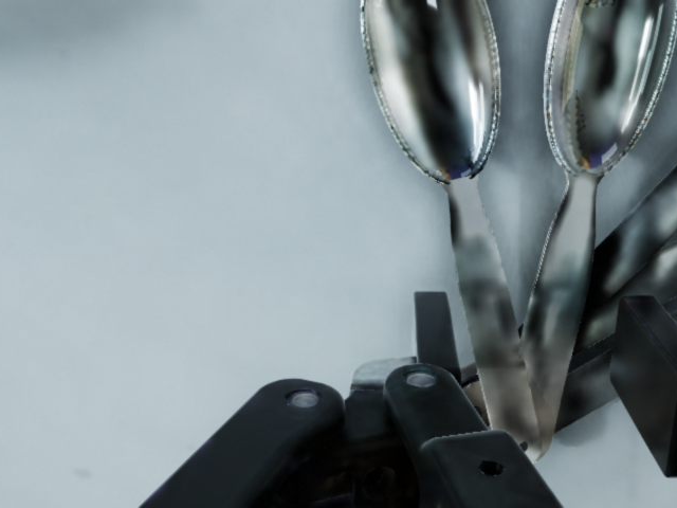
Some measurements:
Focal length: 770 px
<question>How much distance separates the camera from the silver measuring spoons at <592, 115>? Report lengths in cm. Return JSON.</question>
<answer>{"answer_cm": 16.5}</answer>
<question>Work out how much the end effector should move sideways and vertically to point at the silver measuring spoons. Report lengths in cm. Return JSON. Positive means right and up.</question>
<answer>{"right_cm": 1.3, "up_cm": 4.6}</answer>
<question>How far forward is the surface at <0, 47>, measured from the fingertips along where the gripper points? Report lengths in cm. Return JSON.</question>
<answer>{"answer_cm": 1.4}</answer>
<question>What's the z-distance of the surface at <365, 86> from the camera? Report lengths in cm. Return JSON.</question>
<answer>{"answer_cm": 16.6}</answer>
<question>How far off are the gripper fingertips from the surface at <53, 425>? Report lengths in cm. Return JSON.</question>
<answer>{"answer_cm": 11.9}</answer>
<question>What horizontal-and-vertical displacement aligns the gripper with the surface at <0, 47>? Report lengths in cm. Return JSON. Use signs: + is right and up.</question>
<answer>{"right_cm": -11.2, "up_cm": 6.0}</answer>
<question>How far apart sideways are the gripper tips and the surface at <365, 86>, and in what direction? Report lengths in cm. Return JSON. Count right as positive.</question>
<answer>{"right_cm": -3.5}</answer>
